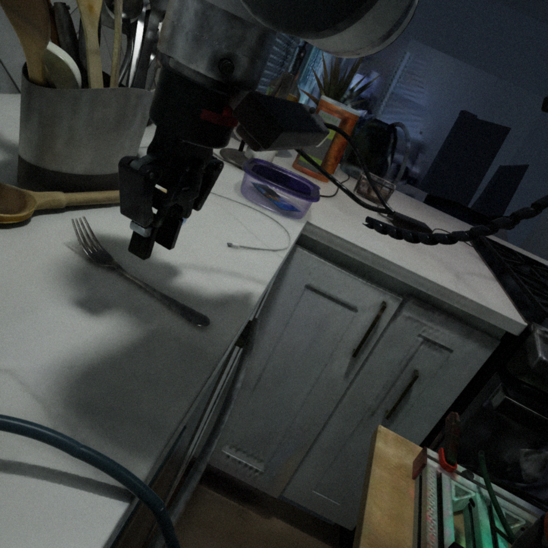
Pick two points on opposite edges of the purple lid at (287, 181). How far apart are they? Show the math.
Actual span ~ 16.8 cm
Endpoints: (244, 162), (320, 196)
Span in the image = sqrt((320 - 244)**2 + (196 - 162)**2) = 83 px
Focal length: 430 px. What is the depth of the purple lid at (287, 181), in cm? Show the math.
Depth = focal length * actual span / span in the image = 430 * 16.8 / 83 = 87.0 cm
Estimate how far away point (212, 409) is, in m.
1.046
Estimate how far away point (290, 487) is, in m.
1.231
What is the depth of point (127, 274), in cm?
46.8
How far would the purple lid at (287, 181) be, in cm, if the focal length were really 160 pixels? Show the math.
Depth = focal length * actual span / span in the image = 160 * 16.8 / 83 = 32.4 cm
